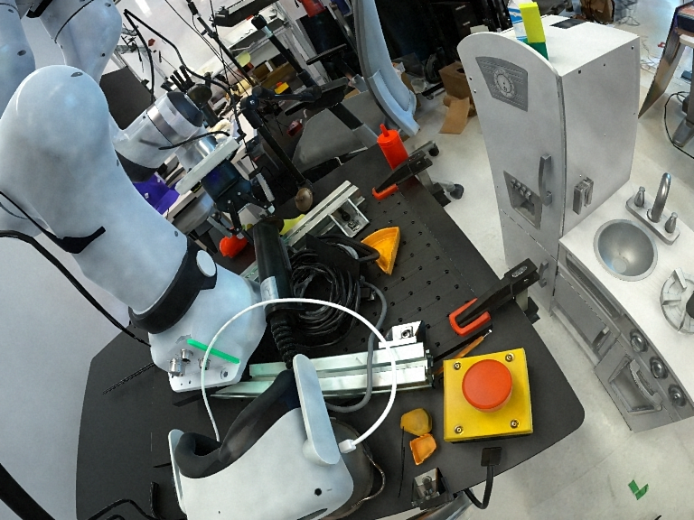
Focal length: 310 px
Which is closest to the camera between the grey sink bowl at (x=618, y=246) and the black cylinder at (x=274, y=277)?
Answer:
The black cylinder
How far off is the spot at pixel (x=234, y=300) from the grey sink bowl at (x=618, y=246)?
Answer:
Approx. 797 mm
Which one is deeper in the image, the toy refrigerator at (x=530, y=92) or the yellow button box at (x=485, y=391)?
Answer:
The toy refrigerator
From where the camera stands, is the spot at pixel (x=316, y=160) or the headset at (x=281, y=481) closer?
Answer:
The headset at (x=281, y=481)
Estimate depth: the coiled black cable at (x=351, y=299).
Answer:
Approx. 366 mm
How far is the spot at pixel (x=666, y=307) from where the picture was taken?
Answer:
Approx. 360 mm
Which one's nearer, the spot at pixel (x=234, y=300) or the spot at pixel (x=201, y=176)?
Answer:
The spot at pixel (x=234, y=300)
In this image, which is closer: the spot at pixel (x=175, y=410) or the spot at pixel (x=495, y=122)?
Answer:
The spot at pixel (x=175, y=410)
